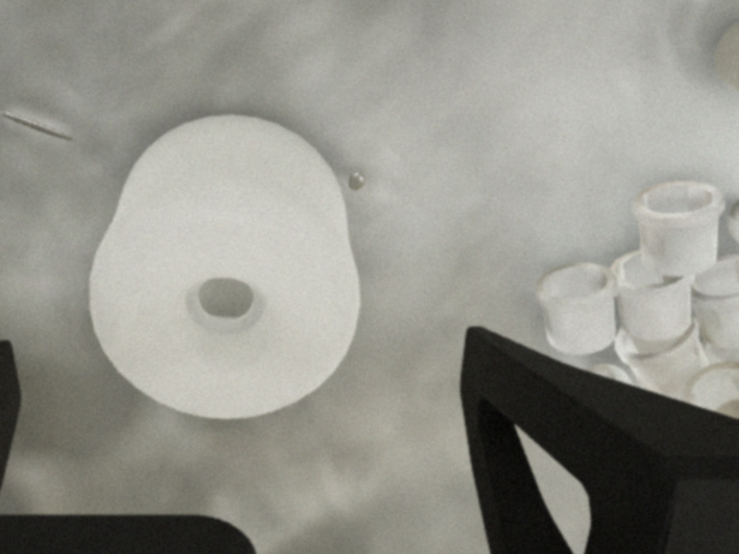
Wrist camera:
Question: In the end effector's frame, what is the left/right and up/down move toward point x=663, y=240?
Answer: 9.9 cm right and 0.2 cm up should do it.

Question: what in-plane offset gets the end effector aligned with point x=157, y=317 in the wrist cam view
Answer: You'd go 1.7 cm left and 0.1 cm up.

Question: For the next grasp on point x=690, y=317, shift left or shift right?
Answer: Right, as far as I can tell.

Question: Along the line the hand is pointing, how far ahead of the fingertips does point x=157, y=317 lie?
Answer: 1.5 cm.

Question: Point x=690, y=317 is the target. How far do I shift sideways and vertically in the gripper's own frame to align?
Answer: To center point x=690, y=317 on the tool axis, the gripper moves 11.1 cm right and 2.0 cm down.

